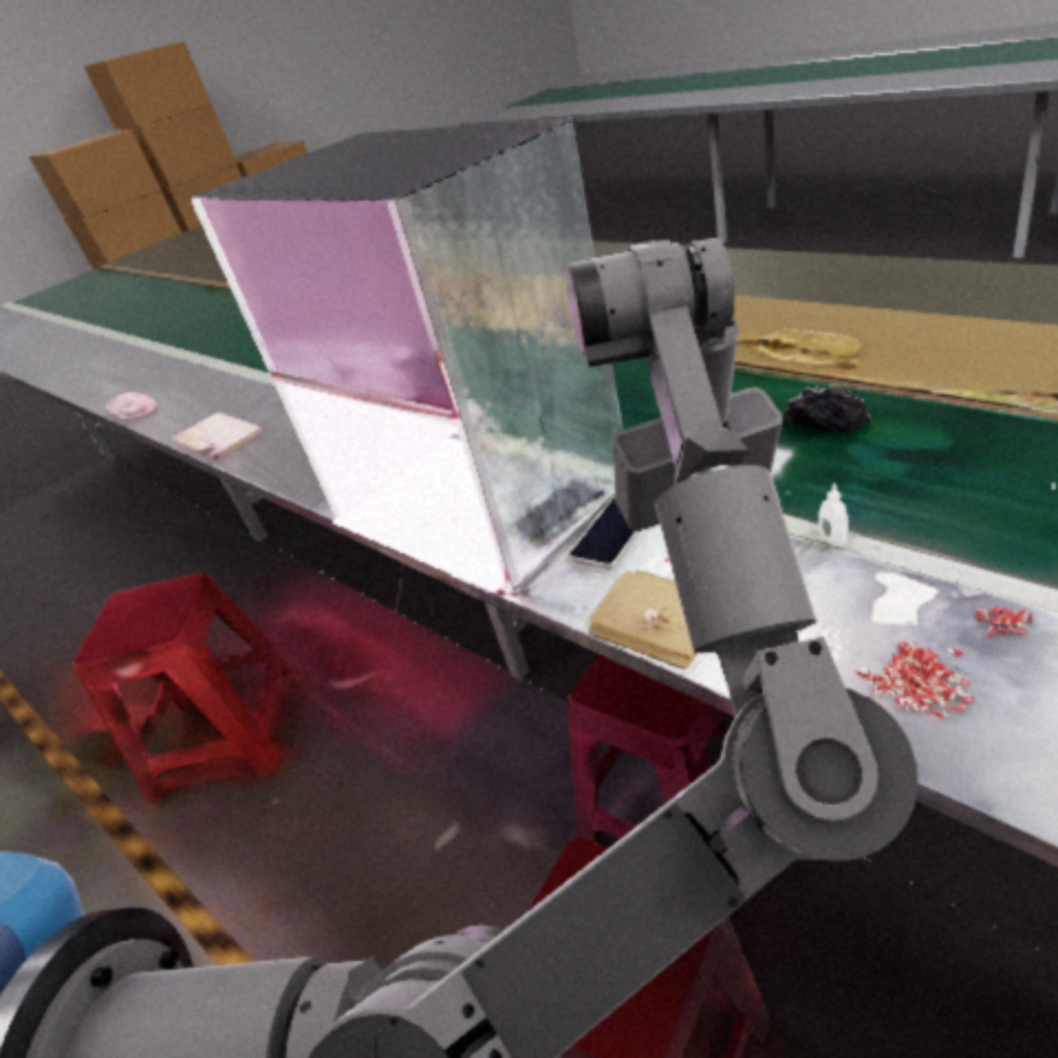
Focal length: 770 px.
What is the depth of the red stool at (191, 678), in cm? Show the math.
Real span: about 48.8 cm
Endpoints: (140, 586), (234, 756)
Span in the image = sqrt((234 - 140)^2 + (756 - 586)^2) = 194 px
Distance from the camera = focal length * real span / span in the image = 770 * 48.8 / 194 = 193.7 cm
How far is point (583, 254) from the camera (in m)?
1.064
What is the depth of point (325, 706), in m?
2.135
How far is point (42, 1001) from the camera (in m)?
0.406
